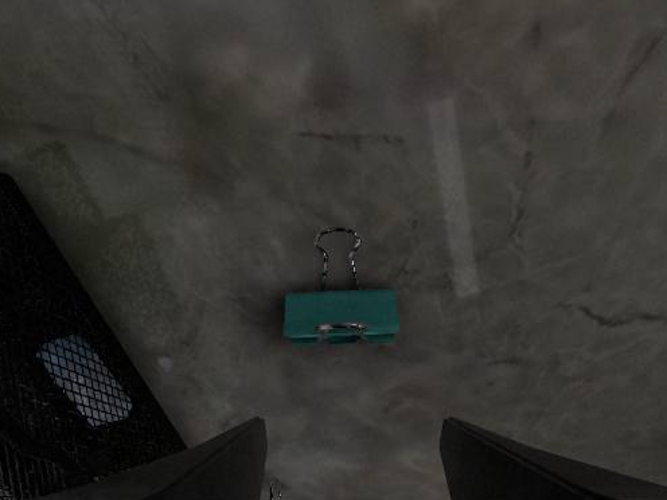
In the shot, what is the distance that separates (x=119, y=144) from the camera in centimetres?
17.4

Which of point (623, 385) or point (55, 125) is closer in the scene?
point (55, 125)

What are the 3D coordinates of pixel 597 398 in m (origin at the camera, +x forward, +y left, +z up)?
(0.241, -0.142, -0.080)

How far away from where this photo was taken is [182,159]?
17.7cm

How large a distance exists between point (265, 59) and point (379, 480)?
0.791ft

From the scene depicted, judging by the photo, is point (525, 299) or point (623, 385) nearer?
point (525, 299)

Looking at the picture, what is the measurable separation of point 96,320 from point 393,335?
0.14 metres

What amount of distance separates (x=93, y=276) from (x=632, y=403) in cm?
28.2

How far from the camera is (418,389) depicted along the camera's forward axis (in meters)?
0.24

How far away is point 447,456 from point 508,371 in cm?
13.5

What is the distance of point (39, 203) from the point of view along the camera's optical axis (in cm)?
18.5

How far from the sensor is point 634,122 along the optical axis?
0.17m

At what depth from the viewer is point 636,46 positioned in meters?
0.16

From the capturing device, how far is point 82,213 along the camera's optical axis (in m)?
0.19

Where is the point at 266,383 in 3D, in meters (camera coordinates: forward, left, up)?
(0.234, 0.035, -0.069)

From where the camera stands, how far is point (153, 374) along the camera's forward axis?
0.756ft

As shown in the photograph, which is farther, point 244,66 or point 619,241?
point 619,241
